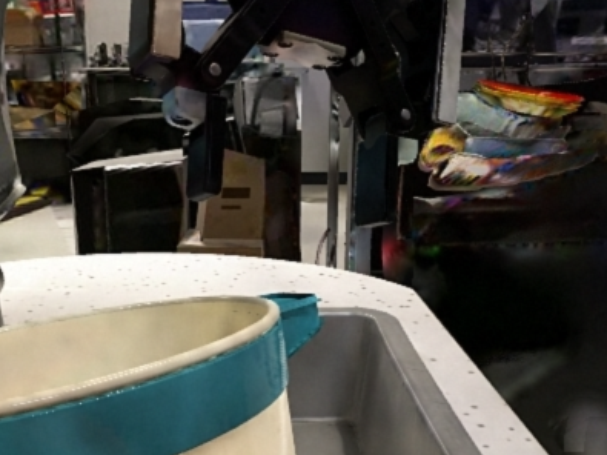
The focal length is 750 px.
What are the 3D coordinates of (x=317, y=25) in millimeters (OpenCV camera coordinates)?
(5, -79, 307)

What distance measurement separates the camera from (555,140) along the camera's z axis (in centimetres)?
105.4

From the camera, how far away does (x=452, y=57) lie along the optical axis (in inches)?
13.09

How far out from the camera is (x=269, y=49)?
1.016 feet

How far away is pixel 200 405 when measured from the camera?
0.462 feet

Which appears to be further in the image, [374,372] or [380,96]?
[374,372]

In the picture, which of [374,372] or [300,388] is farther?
[300,388]

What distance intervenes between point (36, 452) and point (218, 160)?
0.549 ft

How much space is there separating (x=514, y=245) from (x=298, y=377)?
0.75 m

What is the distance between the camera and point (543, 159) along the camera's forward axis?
103.4cm

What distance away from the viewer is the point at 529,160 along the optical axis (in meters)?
1.03

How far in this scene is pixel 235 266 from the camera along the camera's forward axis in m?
0.58

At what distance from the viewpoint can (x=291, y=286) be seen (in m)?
0.53

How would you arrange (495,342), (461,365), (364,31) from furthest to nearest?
1. (495,342)
2. (461,365)
3. (364,31)

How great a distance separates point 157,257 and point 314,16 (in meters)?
0.34

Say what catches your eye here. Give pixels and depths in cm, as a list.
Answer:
- red yellow plate (534, 91): 112.2 cm

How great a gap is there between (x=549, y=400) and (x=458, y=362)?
86.3 cm

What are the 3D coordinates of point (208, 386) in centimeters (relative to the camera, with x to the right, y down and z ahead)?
(-1.8, 3.1, 14.3)
